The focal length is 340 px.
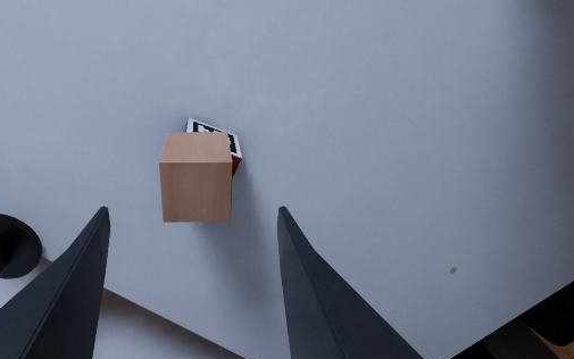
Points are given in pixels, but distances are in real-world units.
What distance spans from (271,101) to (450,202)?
0.614ft

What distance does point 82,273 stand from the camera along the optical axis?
0.109m

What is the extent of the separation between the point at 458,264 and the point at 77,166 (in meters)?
0.361

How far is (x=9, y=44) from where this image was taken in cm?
18.1

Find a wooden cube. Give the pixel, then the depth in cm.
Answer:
(199, 197), 17.9 cm

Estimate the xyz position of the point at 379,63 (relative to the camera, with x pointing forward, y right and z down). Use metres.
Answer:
(0.257, 0.058, -0.086)

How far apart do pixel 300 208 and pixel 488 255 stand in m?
0.191

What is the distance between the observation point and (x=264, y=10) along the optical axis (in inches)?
8.55

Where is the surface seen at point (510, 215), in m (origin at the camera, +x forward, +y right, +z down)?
(0.362, 0.182, 0.026)

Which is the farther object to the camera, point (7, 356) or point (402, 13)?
point (402, 13)

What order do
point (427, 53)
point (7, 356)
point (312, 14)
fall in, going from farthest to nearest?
point (427, 53)
point (312, 14)
point (7, 356)

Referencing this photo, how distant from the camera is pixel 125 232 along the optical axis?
278 mm

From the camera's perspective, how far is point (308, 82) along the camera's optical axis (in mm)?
251

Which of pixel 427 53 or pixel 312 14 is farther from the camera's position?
pixel 427 53

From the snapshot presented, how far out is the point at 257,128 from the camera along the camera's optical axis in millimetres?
259

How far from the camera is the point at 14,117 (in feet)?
0.672

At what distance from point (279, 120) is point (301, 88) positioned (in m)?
0.030

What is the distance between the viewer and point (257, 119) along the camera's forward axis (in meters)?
0.256
